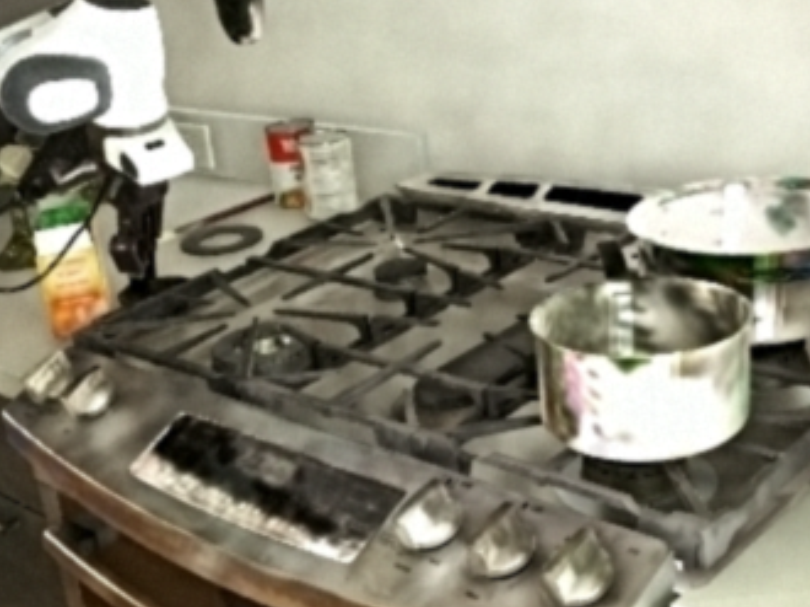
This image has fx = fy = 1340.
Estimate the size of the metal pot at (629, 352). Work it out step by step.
True span ≈ 16.3 cm
Opposite edges: (535, 345), (748, 360)
Span in the image = √((748 - 535)² + (360 - 345)²) = 214 px
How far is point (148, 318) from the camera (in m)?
1.540
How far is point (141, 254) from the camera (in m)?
1.563
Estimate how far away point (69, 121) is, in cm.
135.4
